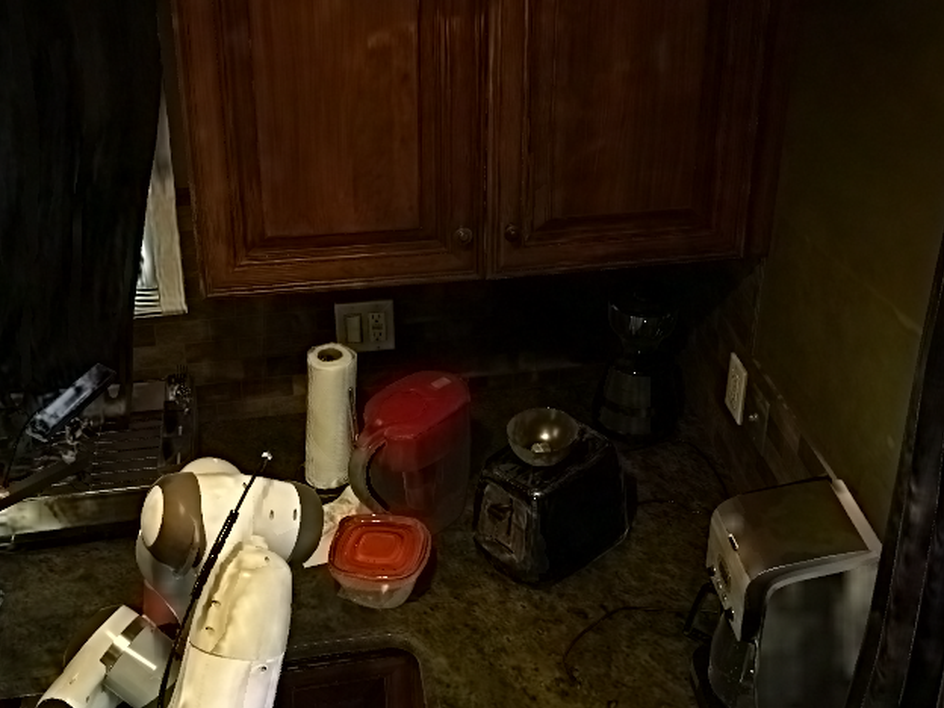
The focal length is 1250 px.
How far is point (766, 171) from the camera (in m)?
2.112
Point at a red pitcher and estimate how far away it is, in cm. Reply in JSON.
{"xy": [407, 480], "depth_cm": 212.9}
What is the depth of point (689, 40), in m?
1.955
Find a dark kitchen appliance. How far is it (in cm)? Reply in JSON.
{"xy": [646, 395], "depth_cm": 246.9}
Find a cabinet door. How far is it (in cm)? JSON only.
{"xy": [630, 5], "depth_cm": 190.5}
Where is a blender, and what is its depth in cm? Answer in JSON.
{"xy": [646, 303], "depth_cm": 242.8}
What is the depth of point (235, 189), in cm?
189.4
